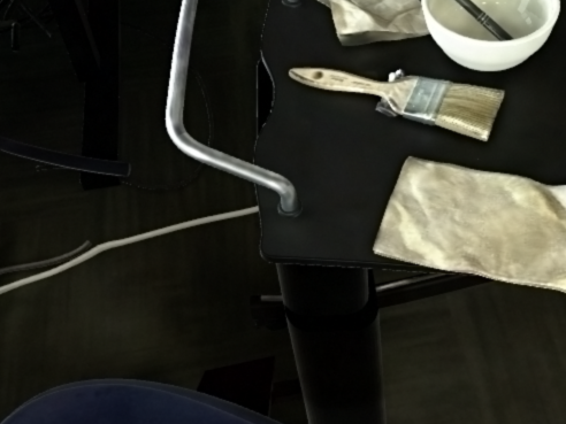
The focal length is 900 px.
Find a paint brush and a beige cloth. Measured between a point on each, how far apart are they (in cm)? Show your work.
Paint brush: pixel (430, 103), depth ≈ 85.3 cm
Beige cloth: pixel (445, 209), depth ≈ 77.7 cm
Difference across the image ≈ 9.3 cm
Depth difference = 85.3 - 77.7 = 7.6 cm
Distance = √(difference across the image² + depth difference²) = √(9.3² + 7.6²) = 12.0 cm
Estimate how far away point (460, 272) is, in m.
0.747
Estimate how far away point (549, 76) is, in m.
0.895
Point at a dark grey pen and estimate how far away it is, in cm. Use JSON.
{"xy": [473, 7], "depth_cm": 89.2}
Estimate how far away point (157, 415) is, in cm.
87.3
